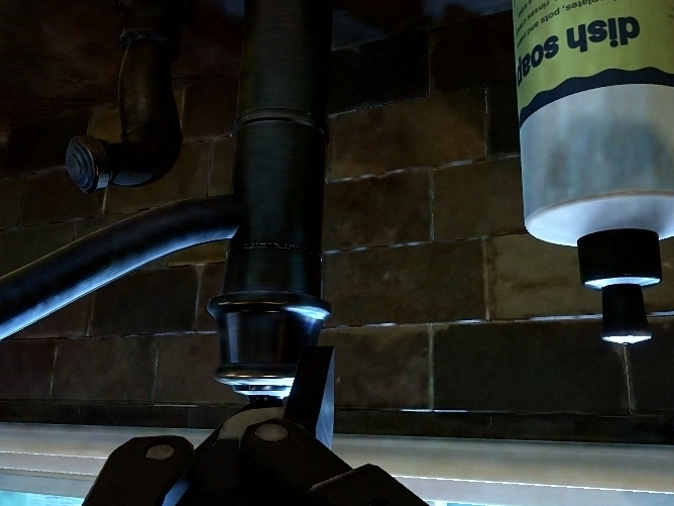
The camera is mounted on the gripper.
Depth of the point at (564, 125) from the viewer, in millimetres? Number only. -> 212
Depth of the sink side sprayer @ (150, 147) from the viewer, in millimetres? Number only. -> 354
Depth of the dish soap bottle @ (620, 106) from the viewer, in millimetres? Number only. -> 203
Depth of the point at (248, 447) from the viewer, in millimetres? Number only. -> 107
Depth of the point at (356, 34) from the viewer, in millimetres? Number only. -> 418
Depth of the point at (311, 355) from the viewer, in millimetres? Number only. -> 148
Give the depth of the point at (665, 54) relative to the camera. I need it in millimetres. Number only. -> 208
